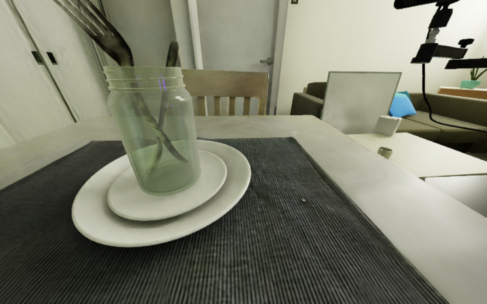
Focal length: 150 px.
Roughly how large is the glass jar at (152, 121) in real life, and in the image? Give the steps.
True size ~ 12.7 cm
Endpoints: (144, 66), (163, 196)
Size in the image = sqrt((163 - 144)**2 + (196 - 66)**2) = 131 px
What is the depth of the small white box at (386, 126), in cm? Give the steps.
True size ~ 14.2 cm
Endpoints: (385, 134), (389, 116)
Size in the image = sqrt((389 - 385)**2 + (134 - 116)**2) = 18 px
Depth = focal length * true size / size in the image = 150 * 14.2 / 18 = 118.3 cm
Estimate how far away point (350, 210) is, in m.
0.178
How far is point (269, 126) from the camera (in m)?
0.438
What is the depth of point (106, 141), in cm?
33.4
